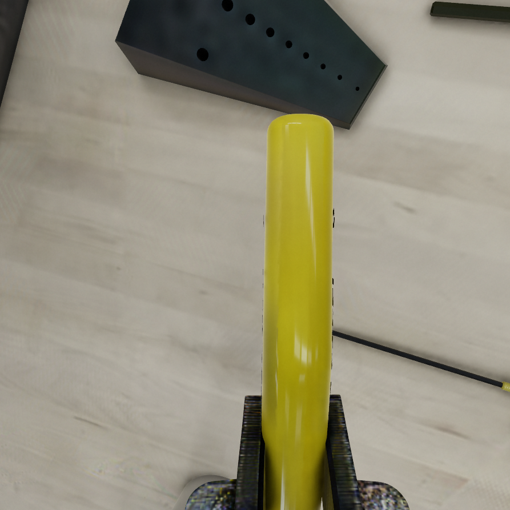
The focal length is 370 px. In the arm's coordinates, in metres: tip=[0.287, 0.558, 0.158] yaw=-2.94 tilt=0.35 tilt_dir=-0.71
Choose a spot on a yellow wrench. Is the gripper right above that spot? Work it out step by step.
Yellow wrench: at (464, 12)
Where the gripper would land: (334, 267)
Offset right in the image ≈ 0.085 m
Offset up in the image ≈ 0.196 m
Image right, in the arm's axes = (cos(yaw), sin(yaw)) = (cos(-2.94), sin(-2.94)) = (-0.980, -0.200)
Image up, in the arm's axes = (-sin(yaw), cos(yaw)) = (0.200, -0.980)
Move = offset right × image right + offset up × image up = 0.085 × (-0.980, -0.200) + 0.196 × (0.200, -0.980) = (-0.044, -0.209) m
Target = tip + move = (0.287, 0.558) + (-0.044, -0.209) = (0.243, 0.349) m
Length of the move = √((-0.044)² + (-0.209)²) = 0.214 m
Lined up (within 0.02 m)? 0.214 ≥ 0.02, so no
